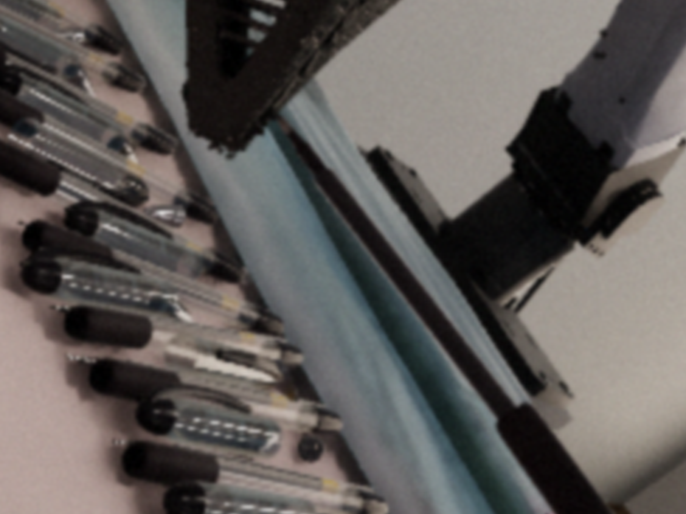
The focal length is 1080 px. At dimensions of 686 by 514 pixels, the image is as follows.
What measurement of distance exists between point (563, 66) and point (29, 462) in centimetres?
112.9

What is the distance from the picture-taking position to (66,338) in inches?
11.05

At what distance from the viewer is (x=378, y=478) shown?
14.55 inches

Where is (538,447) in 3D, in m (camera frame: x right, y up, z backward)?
(0.039, -0.038, -0.223)

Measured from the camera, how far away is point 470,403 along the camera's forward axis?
39.6cm

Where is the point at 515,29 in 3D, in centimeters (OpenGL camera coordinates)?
(18.8, 24.8, -116.2)

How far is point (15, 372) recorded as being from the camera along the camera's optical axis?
252 millimetres

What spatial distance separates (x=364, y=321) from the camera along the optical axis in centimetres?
40.5

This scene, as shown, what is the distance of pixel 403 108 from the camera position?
117.4 cm

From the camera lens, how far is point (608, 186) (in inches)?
24.34

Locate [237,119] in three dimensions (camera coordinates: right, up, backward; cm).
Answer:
(-2.5, 3.3, -25.6)

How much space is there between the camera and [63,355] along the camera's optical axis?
27.4 centimetres

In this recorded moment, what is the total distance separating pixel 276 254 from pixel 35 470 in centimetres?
18.8

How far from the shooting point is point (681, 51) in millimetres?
541
